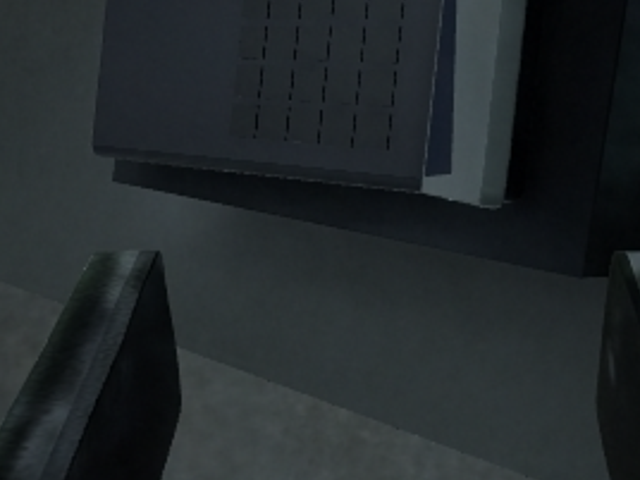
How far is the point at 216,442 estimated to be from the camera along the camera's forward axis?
1.88 m

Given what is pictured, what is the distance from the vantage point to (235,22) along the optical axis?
0.50 m

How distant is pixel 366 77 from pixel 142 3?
15.2cm

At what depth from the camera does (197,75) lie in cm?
51.2

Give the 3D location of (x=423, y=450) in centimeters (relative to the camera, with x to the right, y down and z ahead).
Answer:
(16.4, 32.8, 160.4)

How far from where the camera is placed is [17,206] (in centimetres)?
80.8

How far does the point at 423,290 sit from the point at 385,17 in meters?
0.19

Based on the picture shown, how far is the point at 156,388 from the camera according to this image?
0.336 feet

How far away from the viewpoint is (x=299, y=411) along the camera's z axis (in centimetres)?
176.0

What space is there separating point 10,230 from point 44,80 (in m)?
0.12

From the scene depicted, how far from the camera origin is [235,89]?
1.622 feet

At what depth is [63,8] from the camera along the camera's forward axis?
30.74 inches

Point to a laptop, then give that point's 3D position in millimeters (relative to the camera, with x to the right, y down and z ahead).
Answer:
(395, 44), at (33, -85, 439)

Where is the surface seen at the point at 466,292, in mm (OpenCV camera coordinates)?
(83, 29, 570)
